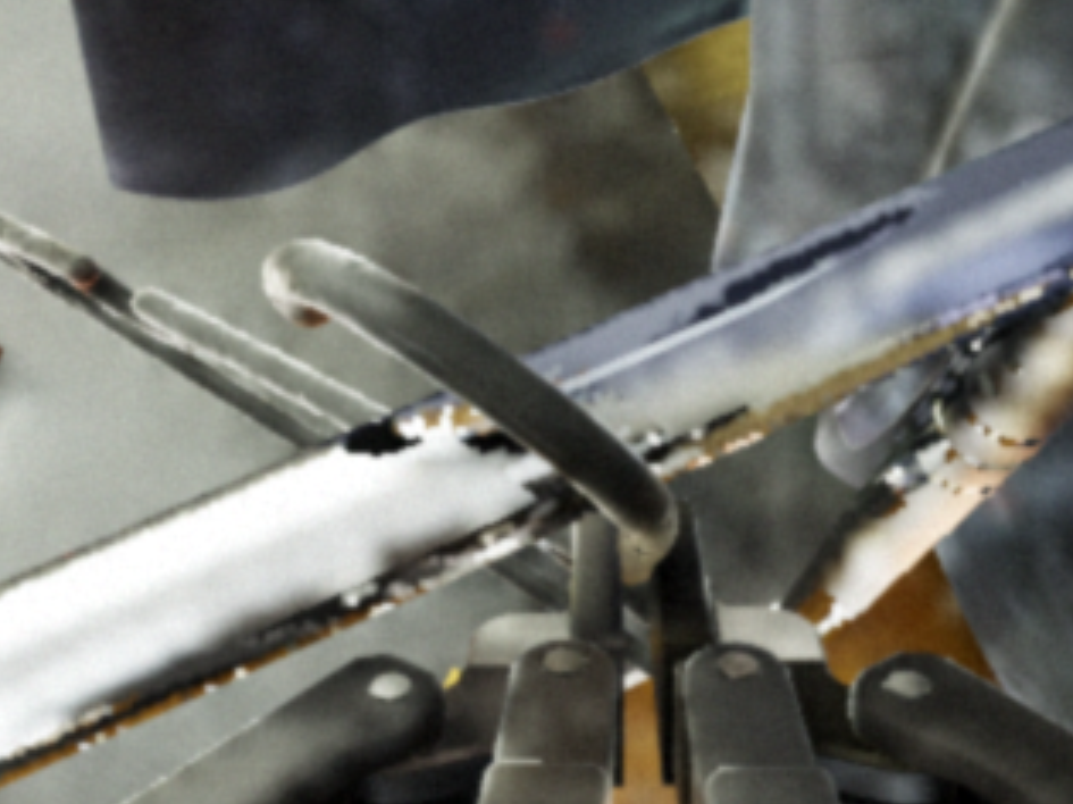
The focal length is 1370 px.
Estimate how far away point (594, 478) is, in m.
0.14
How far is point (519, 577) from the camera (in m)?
0.36
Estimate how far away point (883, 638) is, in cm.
101.1
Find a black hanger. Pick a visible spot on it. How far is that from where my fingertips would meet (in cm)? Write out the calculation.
Where the fingertips would meet: at (636, 563), depth: about 19.8 cm
Black hanger: at (628, 492), depth: about 14.1 cm
Ahead = object depth - fingertip depth = 14.1 - 19.8 = -5.7 cm
Right of the fingertips: about -0.2 cm
Down from the fingertips: about -1.6 cm
Distance = sqrt(ahead^2 + right^2 + down^2) = sqrt((-5.7)^2 + (-0.2)^2 + (-1.6)^2) = 5.9 cm
